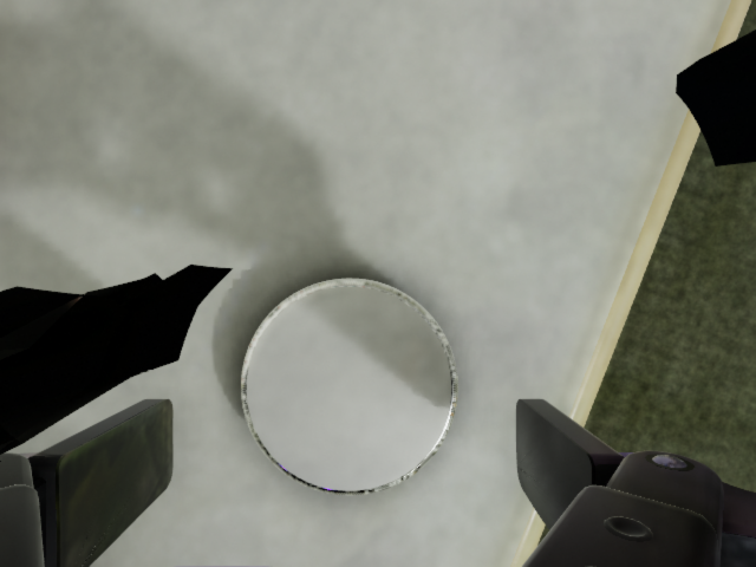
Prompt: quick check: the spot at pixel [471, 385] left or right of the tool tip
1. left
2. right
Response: 2

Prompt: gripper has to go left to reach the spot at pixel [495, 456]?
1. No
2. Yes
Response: 1

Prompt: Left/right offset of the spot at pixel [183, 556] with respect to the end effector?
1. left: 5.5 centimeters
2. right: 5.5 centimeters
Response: 1

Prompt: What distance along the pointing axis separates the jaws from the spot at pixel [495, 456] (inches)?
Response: 0.6 inches.

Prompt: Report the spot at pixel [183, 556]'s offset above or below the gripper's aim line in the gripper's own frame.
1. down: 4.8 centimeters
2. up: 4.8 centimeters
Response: 1

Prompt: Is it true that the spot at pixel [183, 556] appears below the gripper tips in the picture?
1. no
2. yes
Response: 2

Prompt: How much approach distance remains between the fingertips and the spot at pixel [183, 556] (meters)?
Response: 0.016 meters.

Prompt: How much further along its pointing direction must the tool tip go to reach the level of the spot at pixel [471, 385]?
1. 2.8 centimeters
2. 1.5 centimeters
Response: 2

